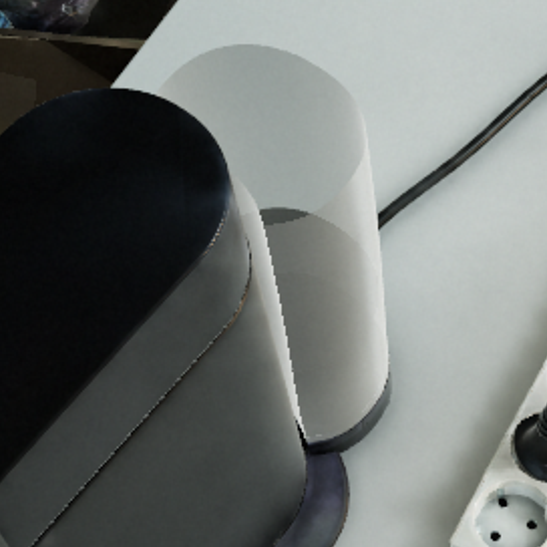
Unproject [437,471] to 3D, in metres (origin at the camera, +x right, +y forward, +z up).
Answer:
(0.085, 0.980, -0.103)

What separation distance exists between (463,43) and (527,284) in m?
0.17

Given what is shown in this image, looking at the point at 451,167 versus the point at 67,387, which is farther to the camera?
the point at 451,167

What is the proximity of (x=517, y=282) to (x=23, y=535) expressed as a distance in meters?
0.40

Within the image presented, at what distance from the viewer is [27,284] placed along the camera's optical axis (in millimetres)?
716

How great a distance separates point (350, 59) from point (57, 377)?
18.31 inches

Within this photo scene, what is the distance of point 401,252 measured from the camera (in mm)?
1046

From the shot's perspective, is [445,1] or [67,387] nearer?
[67,387]

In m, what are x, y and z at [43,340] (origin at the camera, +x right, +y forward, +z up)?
(-0.085, 0.704, -0.025)

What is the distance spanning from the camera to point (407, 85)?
43.29 inches

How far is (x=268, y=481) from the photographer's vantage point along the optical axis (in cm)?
90.1

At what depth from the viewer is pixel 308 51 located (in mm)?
1119

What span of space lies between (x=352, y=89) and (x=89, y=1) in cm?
51.1

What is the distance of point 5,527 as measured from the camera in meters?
0.70

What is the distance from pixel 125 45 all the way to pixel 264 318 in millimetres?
635

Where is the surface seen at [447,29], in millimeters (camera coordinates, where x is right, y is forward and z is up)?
(102, 1116, 144)

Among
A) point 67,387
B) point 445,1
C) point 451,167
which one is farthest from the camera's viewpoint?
point 445,1

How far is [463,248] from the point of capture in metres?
1.04

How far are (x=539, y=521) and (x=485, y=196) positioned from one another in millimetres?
207

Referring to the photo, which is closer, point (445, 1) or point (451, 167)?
point (451, 167)

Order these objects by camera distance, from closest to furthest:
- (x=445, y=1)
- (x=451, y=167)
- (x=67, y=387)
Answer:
(x=67, y=387) → (x=451, y=167) → (x=445, y=1)

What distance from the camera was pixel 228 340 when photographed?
2.545 feet

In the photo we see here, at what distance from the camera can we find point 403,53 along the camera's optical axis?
1111 mm
